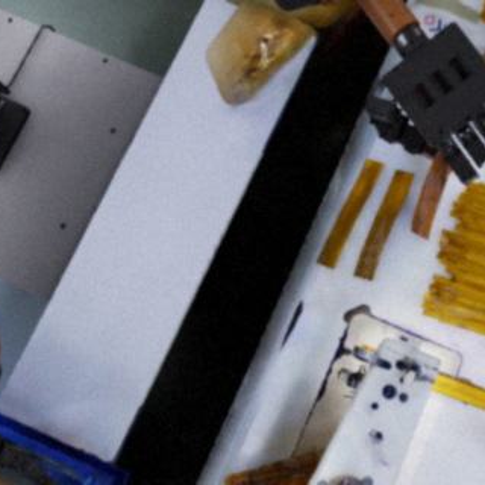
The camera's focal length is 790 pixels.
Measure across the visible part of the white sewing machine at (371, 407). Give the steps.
True span ≈ 18.7 cm
Opposite edges: (320, 388), (431, 430)
Span in the image = √((431 − 320)² + (430 − 388)²) = 119 px
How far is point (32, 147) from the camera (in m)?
1.70
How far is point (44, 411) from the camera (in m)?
1.55
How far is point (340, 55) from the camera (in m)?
1.88
